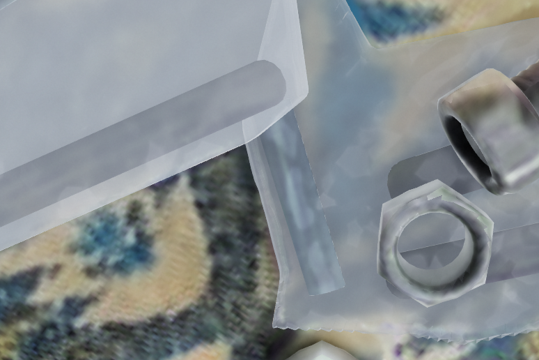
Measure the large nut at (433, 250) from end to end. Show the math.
Real size: about 1.8 cm
Edge pixels: (428, 306), (440, 180)
Apparent size = sqrt((440 - 428)^2 + (306 - 180)^2) = 127 px
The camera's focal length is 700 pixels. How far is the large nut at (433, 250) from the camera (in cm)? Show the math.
Distance from the camera = focal length * real size / apparent size = 700 * 1.8 / 127 = 9.9 cm
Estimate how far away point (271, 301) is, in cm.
11.7
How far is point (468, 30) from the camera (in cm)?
10.5
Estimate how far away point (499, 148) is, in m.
0.086
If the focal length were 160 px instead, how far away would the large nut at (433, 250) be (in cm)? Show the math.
Distance from the camera = focal length * real size / apparent size = 160 * 1.8 / 127 = 2.3 cm
